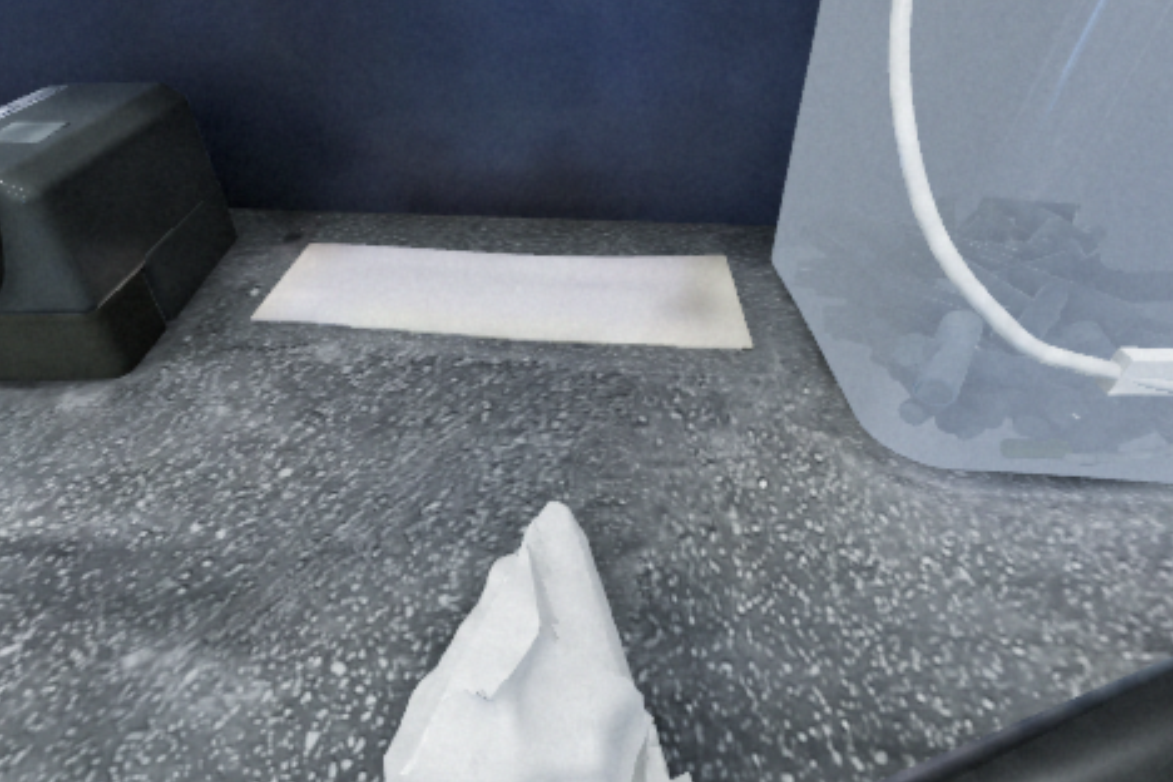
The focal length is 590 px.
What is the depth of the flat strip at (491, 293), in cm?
34.4
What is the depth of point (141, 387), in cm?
28.2
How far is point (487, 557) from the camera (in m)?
0.210
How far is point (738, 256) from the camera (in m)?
0.378
